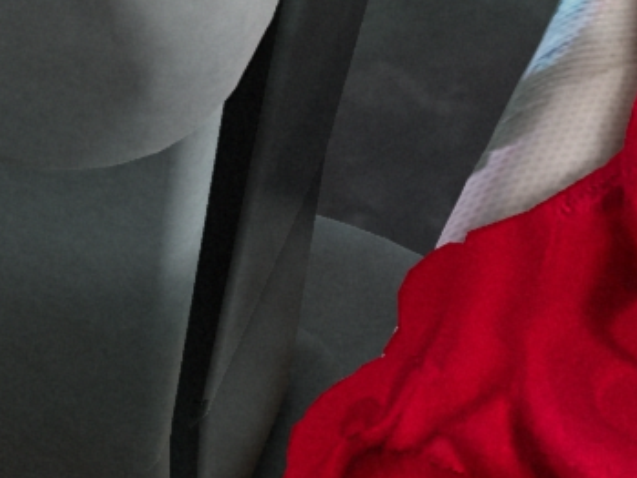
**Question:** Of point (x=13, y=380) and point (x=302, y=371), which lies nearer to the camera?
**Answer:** point (x=13, y=380)

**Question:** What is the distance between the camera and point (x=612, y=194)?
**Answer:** 372 mm

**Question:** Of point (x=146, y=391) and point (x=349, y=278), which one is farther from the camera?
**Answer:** point (x=349, y=278)

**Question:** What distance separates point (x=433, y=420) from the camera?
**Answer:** 334 mm

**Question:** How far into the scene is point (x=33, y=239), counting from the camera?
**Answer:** 422 mm

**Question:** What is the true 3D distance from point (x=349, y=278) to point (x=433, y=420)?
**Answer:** 652 mm

